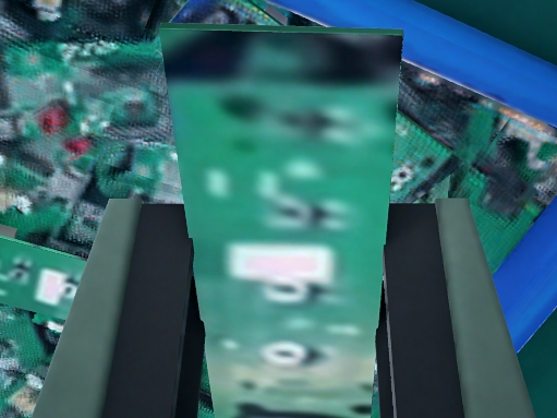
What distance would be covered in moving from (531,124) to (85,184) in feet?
0.428

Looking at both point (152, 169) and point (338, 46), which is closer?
point (338, 46)

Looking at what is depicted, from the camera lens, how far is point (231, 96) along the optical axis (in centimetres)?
10.3

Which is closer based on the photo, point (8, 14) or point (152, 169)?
point (8, 14)

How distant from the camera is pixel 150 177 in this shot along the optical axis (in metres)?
0.266

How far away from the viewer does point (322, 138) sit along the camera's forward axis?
0.106 m

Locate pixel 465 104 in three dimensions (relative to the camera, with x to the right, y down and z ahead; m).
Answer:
(0.053, -0.029, 0.255)

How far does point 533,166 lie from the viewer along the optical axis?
260mm

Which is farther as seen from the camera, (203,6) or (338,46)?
(203,6)

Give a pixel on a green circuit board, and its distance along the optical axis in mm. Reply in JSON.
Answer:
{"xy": [291, 121], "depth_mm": 105}

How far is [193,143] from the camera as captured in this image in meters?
0.108

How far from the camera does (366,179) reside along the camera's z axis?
0.111 m

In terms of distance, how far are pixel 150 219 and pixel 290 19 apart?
131 millimetres

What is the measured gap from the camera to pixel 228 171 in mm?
111

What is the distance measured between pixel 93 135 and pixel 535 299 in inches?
5.45

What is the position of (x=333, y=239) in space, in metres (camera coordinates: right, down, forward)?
(0.007, 0.004, 0.119)

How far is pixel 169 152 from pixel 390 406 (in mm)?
152

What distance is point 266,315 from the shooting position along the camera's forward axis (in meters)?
0.131
